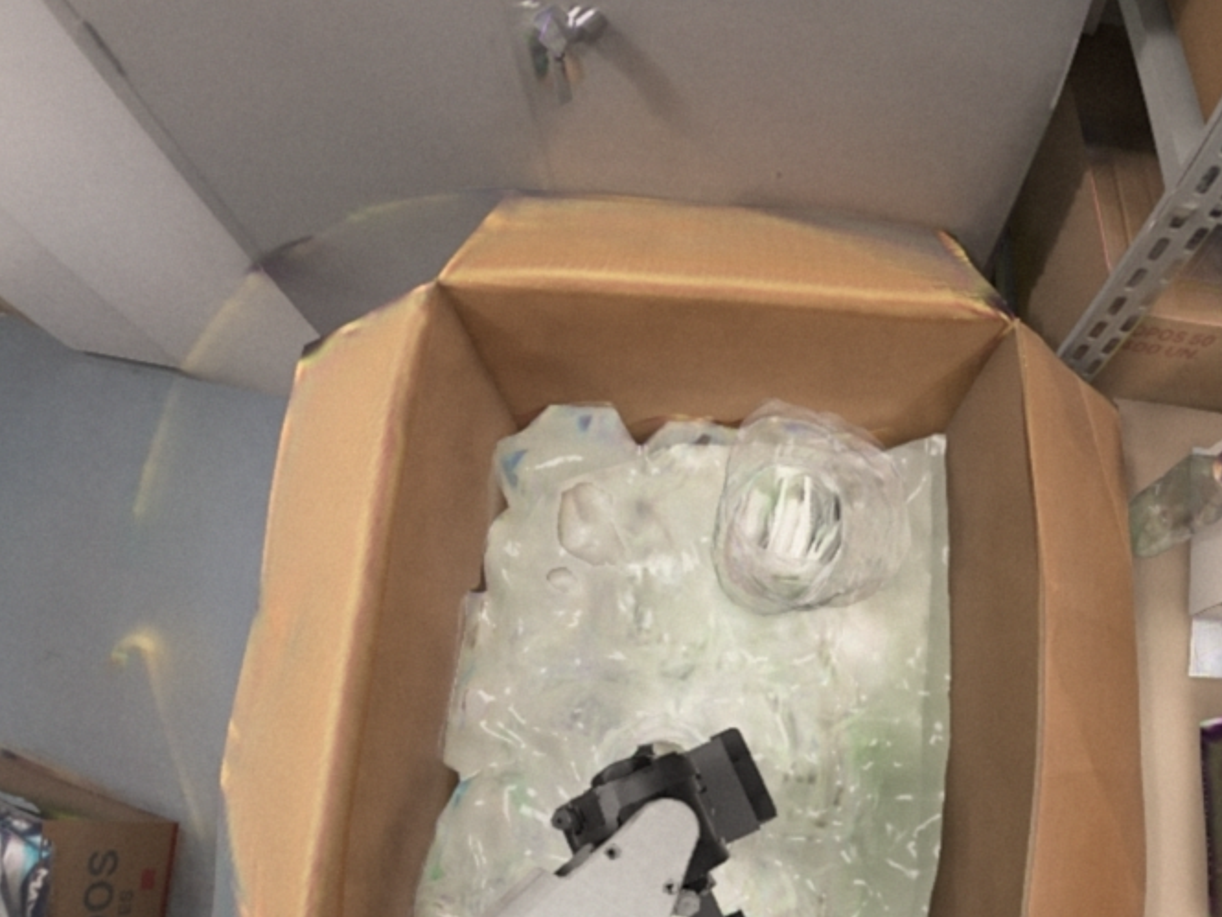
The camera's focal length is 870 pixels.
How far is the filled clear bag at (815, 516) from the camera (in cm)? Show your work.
Actual span ≈ 14.7 cm
Edge pixels: (795, 611), (837, 414)
Span in the image = √((837 - 795)² + (611 - 414)²) = 201 px
Depth = focal length × actual span / span in the image = 870 × 14.7 / 201 = 63.6 cm
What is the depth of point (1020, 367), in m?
0.54
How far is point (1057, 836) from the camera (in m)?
0.43
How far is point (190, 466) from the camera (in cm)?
169.8
